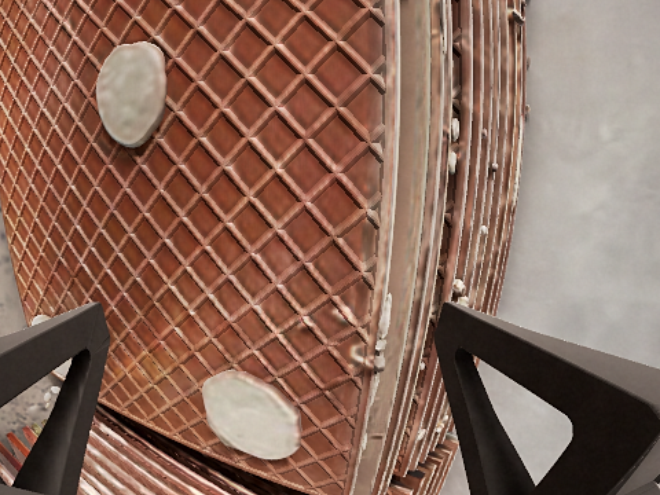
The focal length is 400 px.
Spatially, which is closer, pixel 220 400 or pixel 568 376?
pixel 568 376

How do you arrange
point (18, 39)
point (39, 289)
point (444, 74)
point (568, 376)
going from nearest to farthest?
1. point (568, 376)
2. point (444, 74)
3. point (18, 39)
4. point (39, 289)

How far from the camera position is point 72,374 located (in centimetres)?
8.6

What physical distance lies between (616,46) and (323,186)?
15.8cm

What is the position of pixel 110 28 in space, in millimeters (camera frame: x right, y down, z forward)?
(-91, -98, 139)

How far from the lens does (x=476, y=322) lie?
0.10 metres

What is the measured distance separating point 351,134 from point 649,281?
0.16m

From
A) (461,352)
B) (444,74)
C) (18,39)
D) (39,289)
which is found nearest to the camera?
(461,352)

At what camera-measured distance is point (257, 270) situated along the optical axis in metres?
0.15

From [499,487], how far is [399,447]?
11.1 centimetres

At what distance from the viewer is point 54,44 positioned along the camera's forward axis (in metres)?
0.15

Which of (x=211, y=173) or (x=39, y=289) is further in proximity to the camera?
(x=39, y=289)

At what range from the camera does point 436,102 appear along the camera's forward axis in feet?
0.42

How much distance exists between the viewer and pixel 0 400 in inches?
2.00

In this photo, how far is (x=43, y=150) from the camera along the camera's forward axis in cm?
17.4

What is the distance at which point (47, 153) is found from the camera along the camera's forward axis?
173 millimetres

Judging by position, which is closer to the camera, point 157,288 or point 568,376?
point 568,376

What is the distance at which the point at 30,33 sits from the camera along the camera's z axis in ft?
0.51

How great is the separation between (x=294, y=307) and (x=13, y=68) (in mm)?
212

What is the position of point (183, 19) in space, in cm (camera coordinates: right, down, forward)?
(-5.2, -8.7, 12.9)

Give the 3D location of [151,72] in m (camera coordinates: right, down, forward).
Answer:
(-0.067, -0.070, 0.137)

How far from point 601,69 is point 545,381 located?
0.532 feet

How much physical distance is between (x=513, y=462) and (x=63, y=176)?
222 mm
